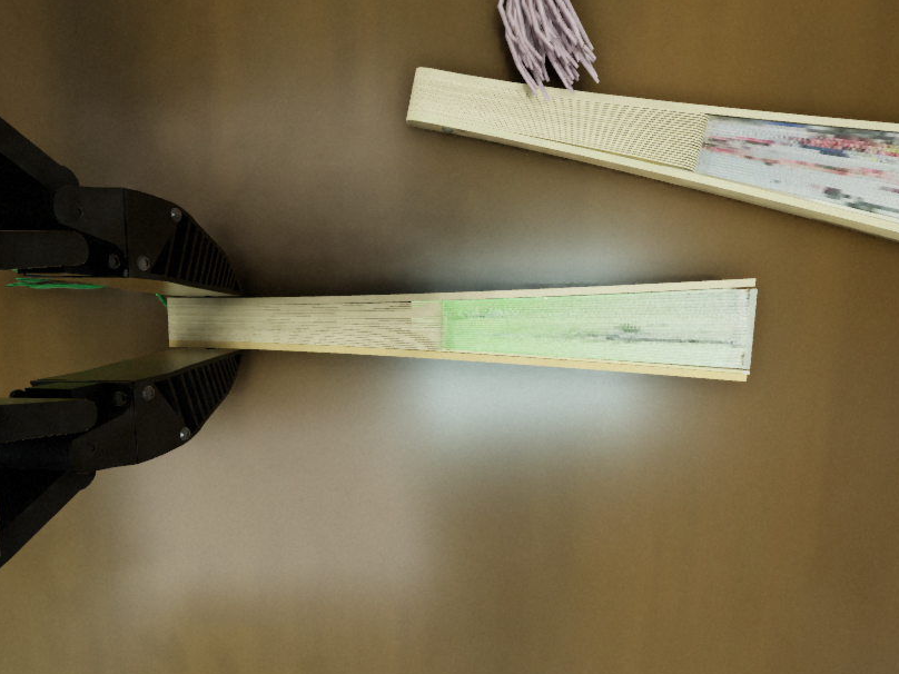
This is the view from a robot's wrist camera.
forward end effector travel left to the surface at (x=263, y=70) (cm) ... 1.4
tool tip to the surface at (x=82, y=165) along axis (cm) ... 1.4
lateral and vertical gripper move to the surface at (x=82, y=165) (cm; count right and down as positive) ... [-6.0, -6.5]
the surface at (x=263, y=70) sideways distance from gripper (cm; count right as positive) ... 1.9
lateral correction for the surface at (x=887, y=648) ... right
approach-axis distance from the jaw tips to the surface at (x=887, y=648) (cm) ... 1.2
wrist-cam vertical offset from the gripper's centerline to the surface at (x=263, y=70) (cm; count down as positive) ... -9.9
